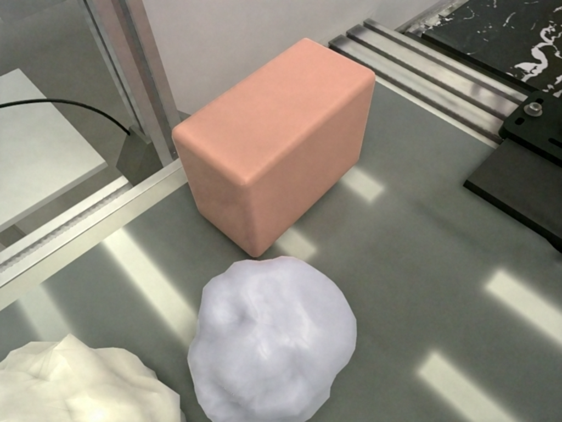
- Euclidean distance the point at (196, 209) to the pink rectangular block at (316, 139): 12 centimeters
- the pink rectangular block at (316, 139) z distance from camera: 24 centimeters
- the point at (267, 342) distance from lens: 18 centimeters
- the point at (132, 144) depth estimate: 32 centimeters
- the point at (443, 245) distance from viewpoint: 29 centimeters
- the point at (196, 209) distance from viewpoint: 31 centimeters
- depth to the point at (279, 249): 29 centimeters
- estimated depth of the point at (480, 236): 29 centimeters
